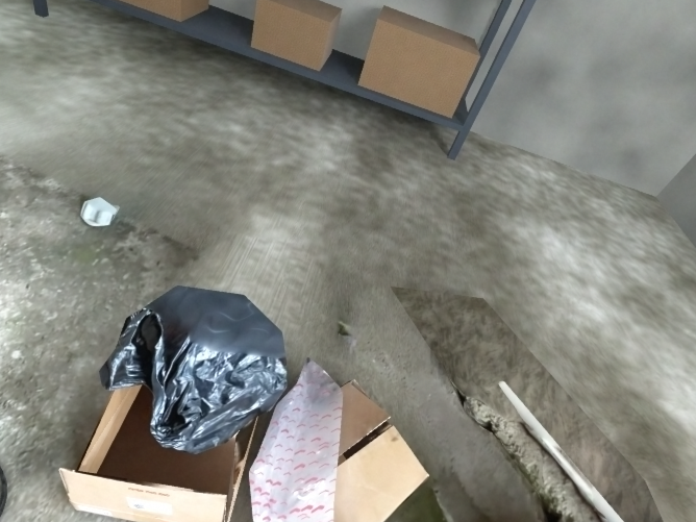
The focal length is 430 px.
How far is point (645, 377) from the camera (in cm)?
143.2
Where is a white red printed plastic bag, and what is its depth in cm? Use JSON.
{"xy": [292, 438], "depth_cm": 80.1}
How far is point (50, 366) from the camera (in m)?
0.911
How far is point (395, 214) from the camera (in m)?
1.722
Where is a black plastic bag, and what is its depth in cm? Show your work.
Pixel: (171, 342)
Edge pixels: (142, 308), (251, 418)
Size in the image = √((251 − 142)² + (418 − 308)²) = 155 px
True size ≈ 29.5 cm
Depth = focal length × true size ÷ size in the image = 430 × 29.5 ÷ 155 = 81.8 cm
